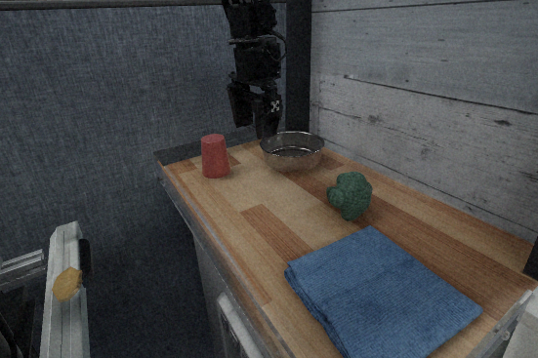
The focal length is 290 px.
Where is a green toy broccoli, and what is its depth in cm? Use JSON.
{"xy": [358, 199], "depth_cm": 29.9}
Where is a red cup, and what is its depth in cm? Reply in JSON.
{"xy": [209, 145], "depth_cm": 39.5}
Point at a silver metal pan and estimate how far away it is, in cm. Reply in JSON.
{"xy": [296, 151], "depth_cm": 47.6}
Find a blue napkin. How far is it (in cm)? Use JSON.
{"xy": [405, 323], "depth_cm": 20.0}
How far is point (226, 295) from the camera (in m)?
0.37
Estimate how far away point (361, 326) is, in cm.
19.9
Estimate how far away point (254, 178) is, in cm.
40.8
